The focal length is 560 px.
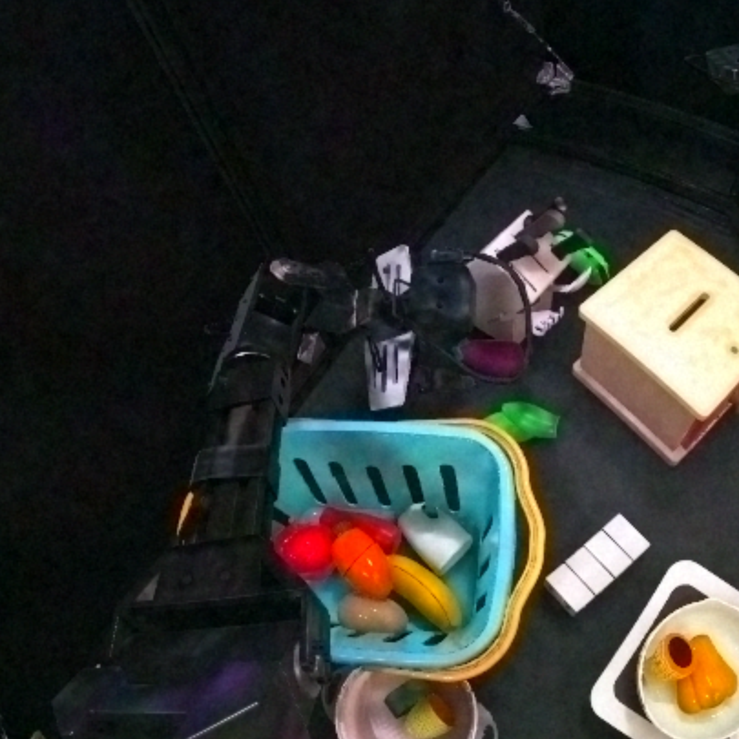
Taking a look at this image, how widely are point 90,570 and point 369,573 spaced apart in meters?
0.269

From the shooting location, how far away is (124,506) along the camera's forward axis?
0.481 meters

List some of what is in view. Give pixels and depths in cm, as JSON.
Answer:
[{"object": "box", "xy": [688, 342], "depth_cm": 42.7}]

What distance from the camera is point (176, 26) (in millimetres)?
312

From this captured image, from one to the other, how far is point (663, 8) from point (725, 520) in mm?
677

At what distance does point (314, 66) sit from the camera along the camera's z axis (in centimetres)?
45.3

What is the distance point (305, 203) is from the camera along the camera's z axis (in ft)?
1.722

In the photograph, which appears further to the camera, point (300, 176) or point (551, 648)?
point (300, 176)

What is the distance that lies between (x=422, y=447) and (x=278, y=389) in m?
0.145

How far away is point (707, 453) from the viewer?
1.571 ft

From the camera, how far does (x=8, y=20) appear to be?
0.239 meters

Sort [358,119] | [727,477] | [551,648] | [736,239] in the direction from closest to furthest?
[551,648], [727,477], [358,119], [736,239]

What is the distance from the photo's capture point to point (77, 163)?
324 mm

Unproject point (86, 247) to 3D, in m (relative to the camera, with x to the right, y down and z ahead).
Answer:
(-0.197, -0.090, 0.357)

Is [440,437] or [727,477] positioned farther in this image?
[727,477]

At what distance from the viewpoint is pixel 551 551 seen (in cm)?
47.2

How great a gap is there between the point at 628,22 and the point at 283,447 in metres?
0.759

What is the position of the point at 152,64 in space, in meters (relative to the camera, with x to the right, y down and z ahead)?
(-0.149, -0.213, 0.334)
